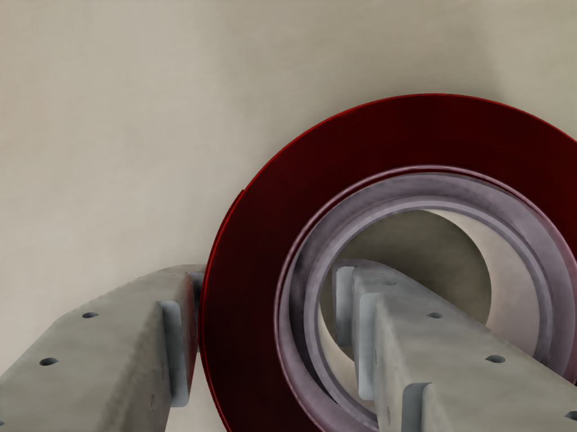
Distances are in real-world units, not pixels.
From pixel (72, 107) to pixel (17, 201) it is 0.021 meters.
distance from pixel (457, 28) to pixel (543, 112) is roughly 0.023 meters
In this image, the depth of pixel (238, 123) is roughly 0.128 meters.
